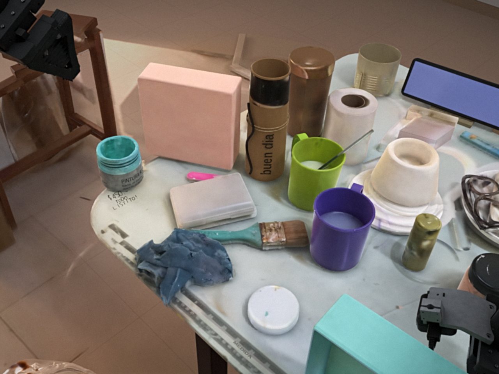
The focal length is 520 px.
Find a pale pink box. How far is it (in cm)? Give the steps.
Position in the image: (210, 119)
Edges: (140, 108), (240, 124)
Size in the image = √((240 − 140)² + (124 − 108)²) = 101 px
Physical size ≈ 16.9 cm
Distance = focal length × physical size / size in the image = 520 × 16.9 / 101 = 87.0 cm
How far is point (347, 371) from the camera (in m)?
0.607
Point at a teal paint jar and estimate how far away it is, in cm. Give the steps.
Position in the image: (121, 172)
Edges: (114, 136), (125, 190)
Size in the image = √((125 − 114)² + (190 − 136)²) = 55 px
Physical size ≈ 9.2 cm
Distance = focal length × physical size / size in the image = 520 × 9.2 / 55 = 87.0 cm
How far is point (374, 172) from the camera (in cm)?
86.8
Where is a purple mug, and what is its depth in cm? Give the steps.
Position in the image: (352, 215)
Edges: (339, 271), (346, 187)
Size in the image = √((346 − 339)² + (271 − 187)²) = 84 px
Physical size ≈ 12.2 cm
Distance = focal length × physical size / size in the image = 520 × 12.2 / 84 = 75.5 cm
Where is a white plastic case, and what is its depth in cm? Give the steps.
Position in the image: (190, 214)
Edges: (173, 211), (249, 193)
Size in the image = √((249 − 173)² + (211 − 193)²) = 78 px
Physical size ≈ 12.4 cm
Distance = focal length × physical size / size in the image = 520 × 12.4 / 78 = 82.7 cm
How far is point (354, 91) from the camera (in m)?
0.924
